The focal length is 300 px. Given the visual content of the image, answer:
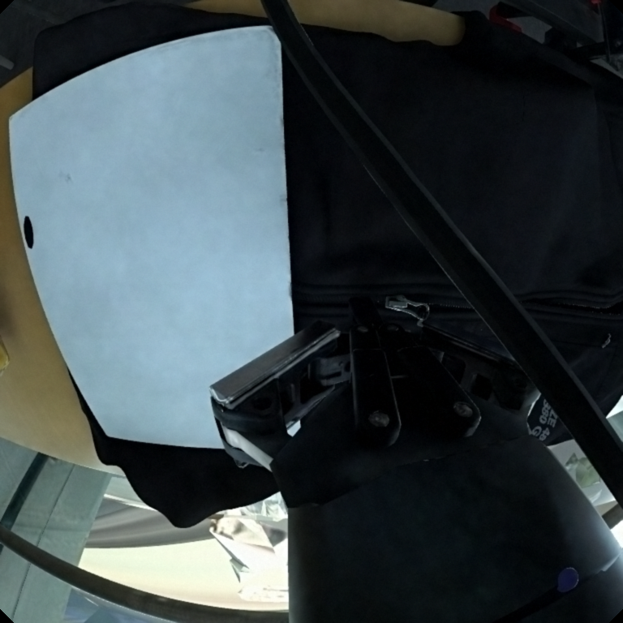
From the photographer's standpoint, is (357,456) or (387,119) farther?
(387,119)

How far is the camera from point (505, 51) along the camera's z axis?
9.8 centimetres

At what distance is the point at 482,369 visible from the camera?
0.342ft

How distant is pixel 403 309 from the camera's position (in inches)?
6.96

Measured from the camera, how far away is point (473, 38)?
10.5 cm

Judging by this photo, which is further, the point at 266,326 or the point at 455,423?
the point at 266,326

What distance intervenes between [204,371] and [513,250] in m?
0.227

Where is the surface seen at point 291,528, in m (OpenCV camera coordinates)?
(-0.004, 0.049, 0.054)

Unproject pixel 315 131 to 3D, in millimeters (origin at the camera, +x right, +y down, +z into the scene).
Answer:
(2, -99, 142)

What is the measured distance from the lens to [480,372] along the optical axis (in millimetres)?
105

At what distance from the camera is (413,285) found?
0.571 feet

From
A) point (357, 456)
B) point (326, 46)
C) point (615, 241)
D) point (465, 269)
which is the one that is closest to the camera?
point (465, 269)

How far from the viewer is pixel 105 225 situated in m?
0.143

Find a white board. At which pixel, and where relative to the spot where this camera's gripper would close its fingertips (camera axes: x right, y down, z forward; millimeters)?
[137,299], offset (-139, -8, -6)

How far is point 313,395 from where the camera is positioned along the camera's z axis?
0.122 metres

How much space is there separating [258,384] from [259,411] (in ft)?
0.037

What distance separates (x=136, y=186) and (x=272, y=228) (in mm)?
82

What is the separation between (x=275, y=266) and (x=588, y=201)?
0.223 meters
